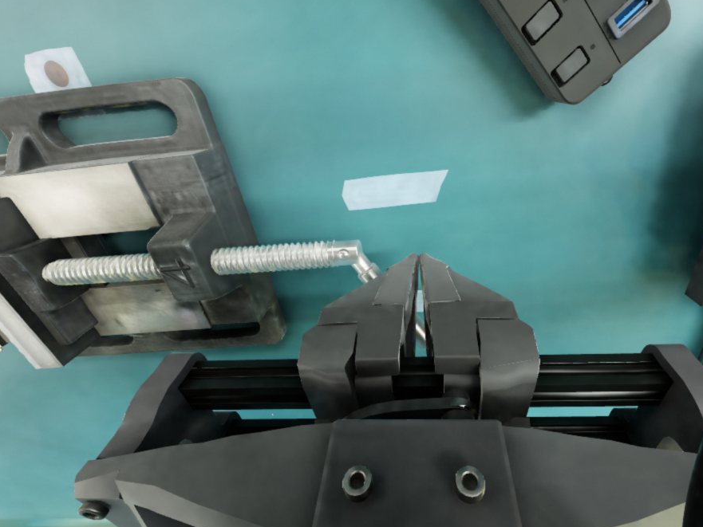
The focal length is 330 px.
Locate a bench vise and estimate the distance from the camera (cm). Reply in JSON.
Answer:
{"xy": [44, 265], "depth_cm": 19.7}

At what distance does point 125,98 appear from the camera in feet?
0.59

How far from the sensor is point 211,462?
69 millimetres

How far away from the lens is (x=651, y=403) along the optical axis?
0.239ft

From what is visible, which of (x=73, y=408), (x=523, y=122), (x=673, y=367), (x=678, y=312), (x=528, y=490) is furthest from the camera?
(x=73, y=408)

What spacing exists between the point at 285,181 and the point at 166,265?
0.237 feet

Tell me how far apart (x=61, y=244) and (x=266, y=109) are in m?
0.13

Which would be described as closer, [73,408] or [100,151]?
[100,151]

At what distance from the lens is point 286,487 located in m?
0.06

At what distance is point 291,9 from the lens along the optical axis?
0.511 feet

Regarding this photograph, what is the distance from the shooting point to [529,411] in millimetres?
247

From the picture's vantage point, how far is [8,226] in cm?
19.1

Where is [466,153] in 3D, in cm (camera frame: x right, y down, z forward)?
(6.3, -5.9, 16.7)

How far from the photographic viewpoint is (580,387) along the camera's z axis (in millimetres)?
74

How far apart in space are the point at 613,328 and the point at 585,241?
0.246 ft

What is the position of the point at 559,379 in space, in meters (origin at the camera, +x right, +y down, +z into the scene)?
(0.055, 0.030, 0.076)

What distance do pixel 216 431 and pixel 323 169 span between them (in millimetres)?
133

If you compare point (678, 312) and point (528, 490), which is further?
point (678, 312)
